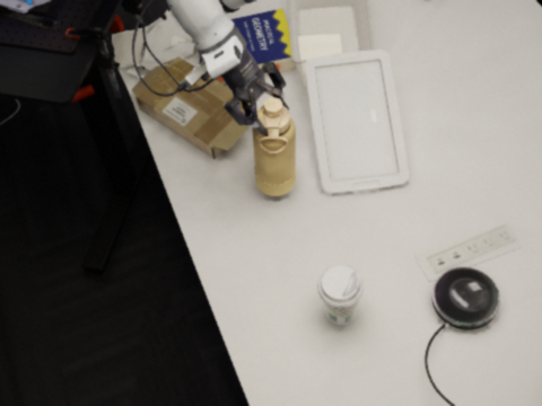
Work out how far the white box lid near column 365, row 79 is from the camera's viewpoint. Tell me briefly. I'd say 2.0m.
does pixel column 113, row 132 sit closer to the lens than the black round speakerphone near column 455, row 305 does no
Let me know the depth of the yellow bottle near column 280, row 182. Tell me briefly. I'd estimate 1.8m.
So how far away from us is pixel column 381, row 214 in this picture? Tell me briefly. Roughly 1.9m.
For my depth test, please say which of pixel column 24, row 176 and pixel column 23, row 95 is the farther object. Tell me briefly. Pixel column 24, row 176, by depth.
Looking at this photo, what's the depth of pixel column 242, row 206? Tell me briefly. Maybe 1.9m.
